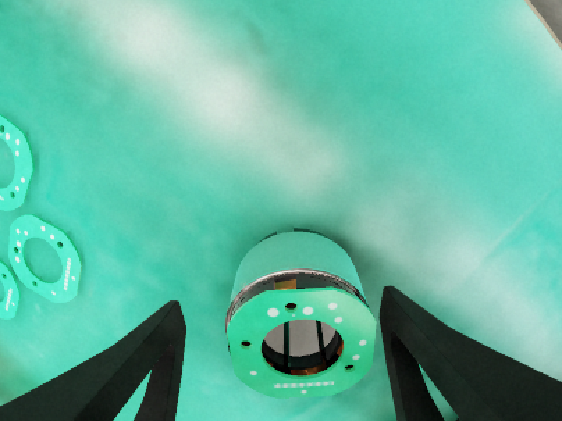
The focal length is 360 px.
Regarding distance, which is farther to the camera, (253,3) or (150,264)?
(150,264)

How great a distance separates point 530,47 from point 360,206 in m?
0.093

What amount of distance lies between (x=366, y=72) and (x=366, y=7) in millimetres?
23

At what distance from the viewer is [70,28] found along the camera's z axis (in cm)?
10.8

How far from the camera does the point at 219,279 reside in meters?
0.140

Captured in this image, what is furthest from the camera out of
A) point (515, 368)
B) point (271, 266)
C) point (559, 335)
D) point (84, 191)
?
point (559, 335)

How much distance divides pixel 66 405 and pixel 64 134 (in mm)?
104

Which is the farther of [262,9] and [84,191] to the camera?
[84,191]

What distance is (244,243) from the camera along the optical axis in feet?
0.442

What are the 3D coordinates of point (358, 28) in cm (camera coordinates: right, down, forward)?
(2.6, -6.0, 10.8)

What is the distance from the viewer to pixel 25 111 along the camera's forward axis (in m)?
0.118

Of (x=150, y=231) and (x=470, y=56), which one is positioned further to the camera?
(x=150, y=231)

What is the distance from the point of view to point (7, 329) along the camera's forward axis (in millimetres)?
157

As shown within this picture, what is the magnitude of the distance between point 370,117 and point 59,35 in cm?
12.1

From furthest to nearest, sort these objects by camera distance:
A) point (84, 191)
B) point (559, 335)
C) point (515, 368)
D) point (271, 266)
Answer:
1. point (559, 335)
2. point (84, 191)
3. point (271, 266)
4. point (515, 368)

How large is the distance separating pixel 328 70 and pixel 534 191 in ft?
0.328

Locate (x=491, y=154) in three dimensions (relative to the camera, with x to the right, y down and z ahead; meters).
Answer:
(0.081, -0.020, 0.122)

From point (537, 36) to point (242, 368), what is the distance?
159 mm

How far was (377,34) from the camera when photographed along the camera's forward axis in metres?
0.109

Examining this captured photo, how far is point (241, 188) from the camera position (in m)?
0.127

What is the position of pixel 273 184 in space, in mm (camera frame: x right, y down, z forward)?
(-3, -9, 127)

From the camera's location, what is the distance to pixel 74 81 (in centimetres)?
11.4

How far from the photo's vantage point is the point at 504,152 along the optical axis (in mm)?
122
